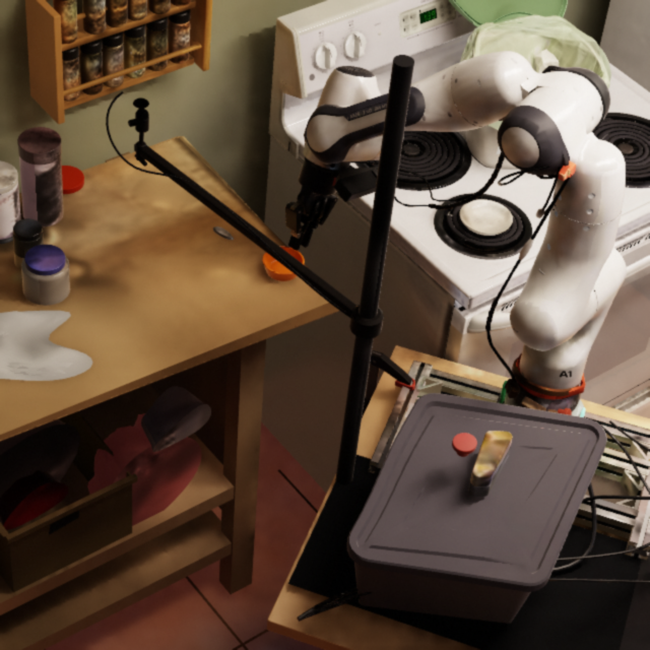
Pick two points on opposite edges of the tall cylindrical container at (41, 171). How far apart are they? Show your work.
Actual span ≈ 19.1 cm
Opposite edges: (38, 126), (45, 226)
Span in the image = √((45 - 38)² + (226 - 126)²) = 100 px
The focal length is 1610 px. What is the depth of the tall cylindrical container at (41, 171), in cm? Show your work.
Depth = focal length · actual span / span in the image = 1610 · 19.1 / 100 = 307.5 cm
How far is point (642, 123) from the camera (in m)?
3.414
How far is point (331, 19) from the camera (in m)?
3.165
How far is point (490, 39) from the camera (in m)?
3.184
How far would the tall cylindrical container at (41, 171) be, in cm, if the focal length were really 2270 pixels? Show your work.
Depth = focal length · actual span / span in the image = 2270 · 19.1 / 100 = 433.6 cm
